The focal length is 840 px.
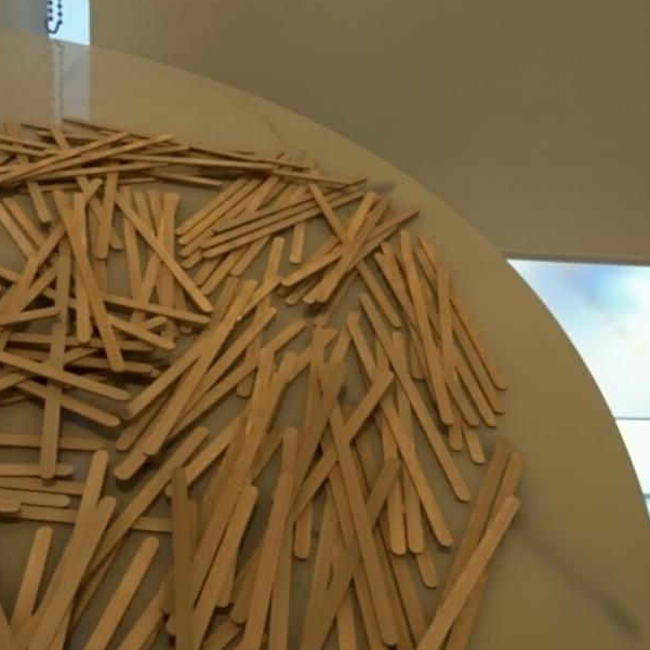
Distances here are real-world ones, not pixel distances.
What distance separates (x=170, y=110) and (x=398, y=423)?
0.330 meters

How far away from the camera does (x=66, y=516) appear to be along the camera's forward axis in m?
0.293

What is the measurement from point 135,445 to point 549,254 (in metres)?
0.643

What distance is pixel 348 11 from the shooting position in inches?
27.43

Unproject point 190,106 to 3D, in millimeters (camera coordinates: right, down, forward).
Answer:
(-96, -156, 600)

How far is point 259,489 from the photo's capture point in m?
0.322

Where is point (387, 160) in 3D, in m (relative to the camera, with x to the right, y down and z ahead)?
(0.057, -0.151, 0.786)

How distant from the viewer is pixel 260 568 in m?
0.284

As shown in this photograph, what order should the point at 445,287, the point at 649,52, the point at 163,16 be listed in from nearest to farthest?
the point at 445,287 → the point at 163,16 → the point at 649,52

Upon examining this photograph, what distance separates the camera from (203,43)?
69.1 cm

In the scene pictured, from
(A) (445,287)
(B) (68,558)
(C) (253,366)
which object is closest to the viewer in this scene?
(B) (68,558)

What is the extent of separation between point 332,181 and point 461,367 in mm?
171

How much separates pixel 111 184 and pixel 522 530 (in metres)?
0.297

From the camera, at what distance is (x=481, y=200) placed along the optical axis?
2.723 ft

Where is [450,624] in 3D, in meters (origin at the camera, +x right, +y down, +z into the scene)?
(0.042, 0.101, 0.283)

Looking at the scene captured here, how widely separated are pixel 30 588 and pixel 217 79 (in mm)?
533

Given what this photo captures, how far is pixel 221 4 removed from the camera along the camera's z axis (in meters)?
0.675

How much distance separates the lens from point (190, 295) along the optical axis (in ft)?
1.327

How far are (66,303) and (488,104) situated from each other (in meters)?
0.509

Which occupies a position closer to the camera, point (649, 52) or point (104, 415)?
point (104, 415)

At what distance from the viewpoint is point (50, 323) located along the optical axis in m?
0.380

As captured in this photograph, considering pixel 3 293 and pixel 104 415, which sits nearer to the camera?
pixel 104 415

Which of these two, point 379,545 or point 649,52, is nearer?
point 379,545
